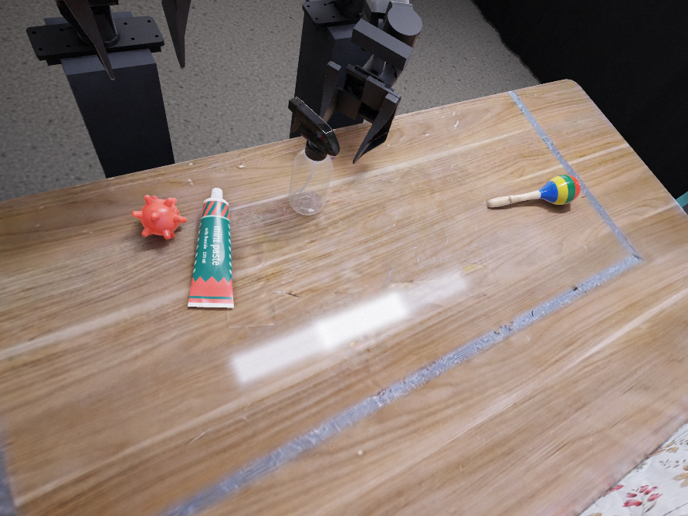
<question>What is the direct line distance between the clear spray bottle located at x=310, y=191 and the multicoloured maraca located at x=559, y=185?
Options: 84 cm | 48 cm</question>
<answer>48 cm</answer>
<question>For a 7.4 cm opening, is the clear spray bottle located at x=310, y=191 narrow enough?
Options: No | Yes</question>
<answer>Yes</answer>
